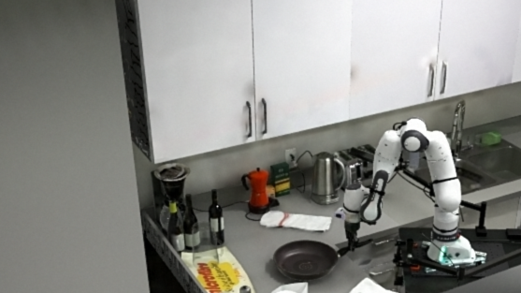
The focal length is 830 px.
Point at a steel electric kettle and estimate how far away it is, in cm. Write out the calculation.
Pixel: (323, 160)
Edges: (326, 204), (329, 152)
Size in pixels = √((329 − 326)² + (204 − 152)²) = 52 px
True size ≈ 28.7 cm
Distance = focal length × true size / size in pixels = 830 × 28.7 / 52 = 458.1 cm
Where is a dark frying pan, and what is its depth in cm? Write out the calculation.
Pixel: (315, 262)
Edges: (273, 260), (337, 260)
Size in pixels = 337 − 273 = 64 px
True size ≈ 31.3 cm
Distance = focal length × true size / size in pixels = 830 × 31.3 / 64 = 405.9 cm
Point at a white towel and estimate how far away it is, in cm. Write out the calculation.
Pixel: (303, 224)
Edges: (261, 218), (330, 224)
Size in pixels = √((330 − 261)² + (224 − 218)²) = 69 px
True size ≈ 36.9 cm
Distance = focal length × true size / size in pixels = 830 × 36.9 / 69 = 443.9 cm
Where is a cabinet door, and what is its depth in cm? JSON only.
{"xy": [205, 91], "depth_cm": 385.5}
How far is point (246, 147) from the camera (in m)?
4.479
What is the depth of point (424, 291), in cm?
375.8
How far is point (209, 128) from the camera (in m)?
3.958
